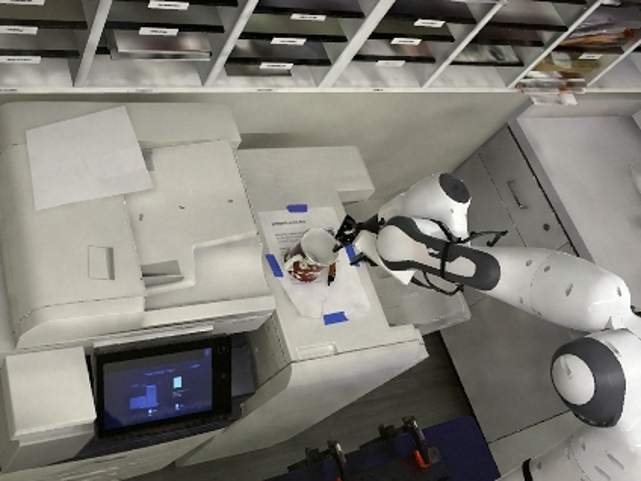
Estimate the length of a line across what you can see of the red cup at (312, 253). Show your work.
Physical size ≈ 12.6 cm
Edges: (291, 275), (331, 235)
Size in the image = √((331 − 291)² + (275 − 235)²) = 57 px
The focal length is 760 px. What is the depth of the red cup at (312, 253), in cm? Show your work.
Depth = focal length × physical size / size in the image = 760 × 12.6 / 57 = 168.0 cm
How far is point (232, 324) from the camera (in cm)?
162.8
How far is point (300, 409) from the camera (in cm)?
194.0
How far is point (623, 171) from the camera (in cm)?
260.0
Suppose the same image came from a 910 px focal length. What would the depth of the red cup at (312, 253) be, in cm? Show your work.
Depth = focal length × physical size / size in the image = 910 × 12.6 / 57 = 201.2 cm
